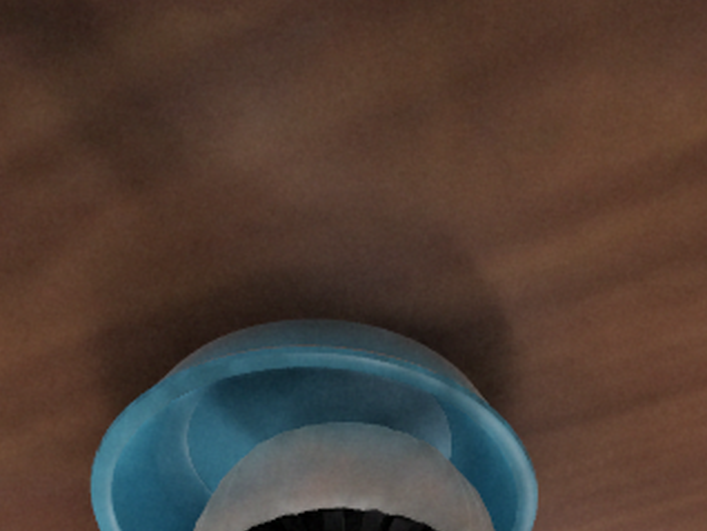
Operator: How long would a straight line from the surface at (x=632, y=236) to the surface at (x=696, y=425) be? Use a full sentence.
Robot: The vector from the surface at (x=632, y=236) to the surface at (x=696, y=425) has a length of 46 millimeters.
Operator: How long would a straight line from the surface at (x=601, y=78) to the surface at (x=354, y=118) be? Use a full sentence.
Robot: The vector from the surface at (x=601, y=78) to the surface at (x=354, y=118) has a length of 32 millimeters.
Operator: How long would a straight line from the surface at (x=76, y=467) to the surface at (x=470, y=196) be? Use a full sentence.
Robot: The vector from the surface at (x=76, y=467) to the surface at (x=470, y=196) has a length of 92 millimeters.
